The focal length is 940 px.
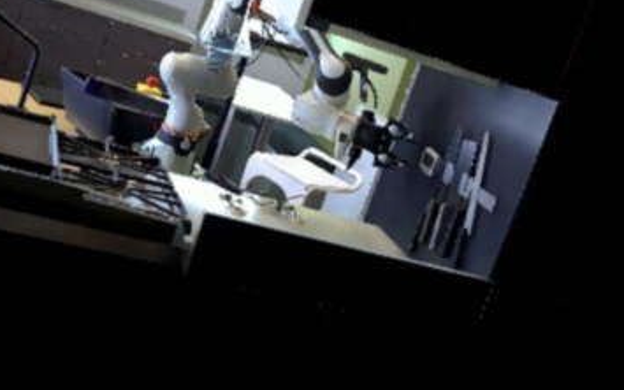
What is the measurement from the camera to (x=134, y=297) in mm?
1928

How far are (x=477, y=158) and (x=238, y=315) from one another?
28.80 inches

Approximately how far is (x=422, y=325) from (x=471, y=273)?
0.634 feet

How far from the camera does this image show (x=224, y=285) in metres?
1.952

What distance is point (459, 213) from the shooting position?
7.507 feet

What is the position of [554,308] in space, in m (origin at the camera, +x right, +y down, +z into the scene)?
(0.585, 0.274, 2.235)

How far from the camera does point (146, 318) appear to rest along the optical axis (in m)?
1.950

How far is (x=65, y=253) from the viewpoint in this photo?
1861 mm

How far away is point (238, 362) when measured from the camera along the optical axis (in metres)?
2.016

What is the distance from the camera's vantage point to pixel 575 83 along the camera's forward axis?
2.061 m

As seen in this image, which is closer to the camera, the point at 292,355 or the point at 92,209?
the point at 92,209

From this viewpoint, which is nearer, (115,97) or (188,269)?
(188,269)

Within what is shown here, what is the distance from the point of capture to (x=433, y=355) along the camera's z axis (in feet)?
7.049

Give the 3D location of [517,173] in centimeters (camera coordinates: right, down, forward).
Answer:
(47.0, -5.0, 211.8)

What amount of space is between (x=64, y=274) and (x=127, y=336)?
18.8 cm

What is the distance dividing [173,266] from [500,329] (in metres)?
0.799

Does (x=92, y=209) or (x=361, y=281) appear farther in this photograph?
(x=361, y=281)
